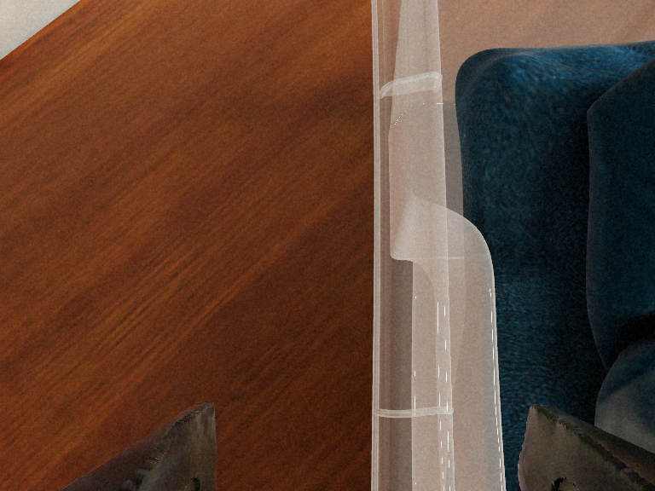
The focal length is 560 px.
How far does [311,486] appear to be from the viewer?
199 mm

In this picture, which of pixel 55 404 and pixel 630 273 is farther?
pixel 55 404

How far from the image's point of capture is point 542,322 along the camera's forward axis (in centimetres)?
15.3

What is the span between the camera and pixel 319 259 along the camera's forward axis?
219 millimetres

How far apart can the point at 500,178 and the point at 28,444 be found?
18.6cm

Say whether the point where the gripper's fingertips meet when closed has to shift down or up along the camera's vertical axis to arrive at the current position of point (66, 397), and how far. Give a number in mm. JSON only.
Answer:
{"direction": "down", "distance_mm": 22}

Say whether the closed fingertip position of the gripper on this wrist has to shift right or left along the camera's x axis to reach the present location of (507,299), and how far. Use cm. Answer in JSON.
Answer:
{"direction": "right", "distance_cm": 4.2}

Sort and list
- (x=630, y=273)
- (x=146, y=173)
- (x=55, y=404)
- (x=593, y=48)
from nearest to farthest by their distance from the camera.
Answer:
(x=630, y=273)
(x=593, y=48)
(x=55, y=404)
(x=146, y=173)

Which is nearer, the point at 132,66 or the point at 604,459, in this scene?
the point at 604,459

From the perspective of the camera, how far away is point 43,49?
0.240 meters

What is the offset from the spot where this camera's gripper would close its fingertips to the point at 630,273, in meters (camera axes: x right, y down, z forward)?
(0.053, -0.029, 0.012)

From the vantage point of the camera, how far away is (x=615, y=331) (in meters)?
0.123

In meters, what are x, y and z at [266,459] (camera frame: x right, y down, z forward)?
(-0.022, 0.077, 0.201)

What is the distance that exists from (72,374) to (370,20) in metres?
0.189

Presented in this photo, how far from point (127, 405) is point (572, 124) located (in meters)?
0.175

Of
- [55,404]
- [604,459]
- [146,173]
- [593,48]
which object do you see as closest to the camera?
[604,459]

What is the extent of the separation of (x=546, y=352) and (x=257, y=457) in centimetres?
10.9

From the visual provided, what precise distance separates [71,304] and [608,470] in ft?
0.643

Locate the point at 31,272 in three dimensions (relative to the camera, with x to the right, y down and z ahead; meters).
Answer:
(-0.115, 0.010, 0.216)

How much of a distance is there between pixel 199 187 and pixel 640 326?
0.164 metres

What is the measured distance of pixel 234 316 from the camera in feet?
0.700

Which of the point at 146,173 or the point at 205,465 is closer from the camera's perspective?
the point at 205,465

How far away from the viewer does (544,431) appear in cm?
8.9

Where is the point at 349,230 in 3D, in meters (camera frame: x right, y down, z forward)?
(0.009, -0.006, 0.222)

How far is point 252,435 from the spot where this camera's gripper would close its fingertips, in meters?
0.115

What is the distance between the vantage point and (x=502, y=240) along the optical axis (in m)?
0.157

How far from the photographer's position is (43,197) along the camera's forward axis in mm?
224
